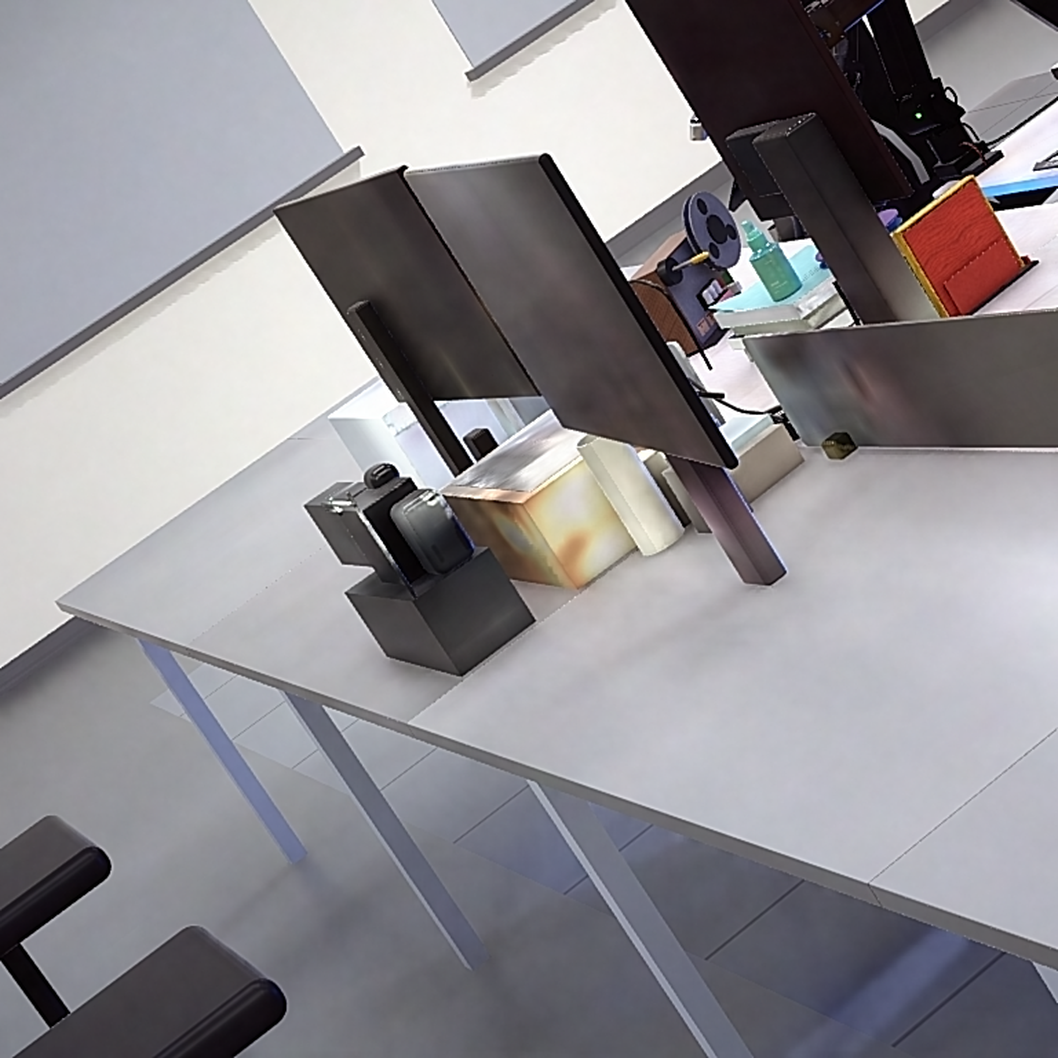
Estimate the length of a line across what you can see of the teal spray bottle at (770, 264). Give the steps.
Real size ≈ 11.8 cm
Opposite edges: (745, 221), (790, 296)
Apparent size = √((790 - 745)² + (296 - 221)²) = 87 px
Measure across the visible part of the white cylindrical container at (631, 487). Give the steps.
Real size ≈ 6.0 cm
Opposite edges: (610, 501), (651, 475)
Apparent size = √((651 - 610)² + (501 - 475)²) = 49 px
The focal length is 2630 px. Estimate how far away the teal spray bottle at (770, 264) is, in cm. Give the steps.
Depth = focal length × real size / apparent size = 2630 × 11.8 / 87 = 356.7 cm
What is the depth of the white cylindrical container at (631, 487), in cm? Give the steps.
Depth = focal length × real size / apparent size = 2630 × 6.0 / 49 = 322.0 cm
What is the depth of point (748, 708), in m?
2.57
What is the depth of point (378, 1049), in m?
4.43
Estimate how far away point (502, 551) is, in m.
3.47
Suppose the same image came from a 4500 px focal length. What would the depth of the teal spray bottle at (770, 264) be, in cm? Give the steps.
Depth = focal length × real size / apparent size = 4500 × 11.8 / 87 = 610.3 cm
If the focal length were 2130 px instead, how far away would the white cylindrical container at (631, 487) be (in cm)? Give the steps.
Depth = focal length × real size / apparent size = 2130 × 6.0 / 49 = 260.8 cm
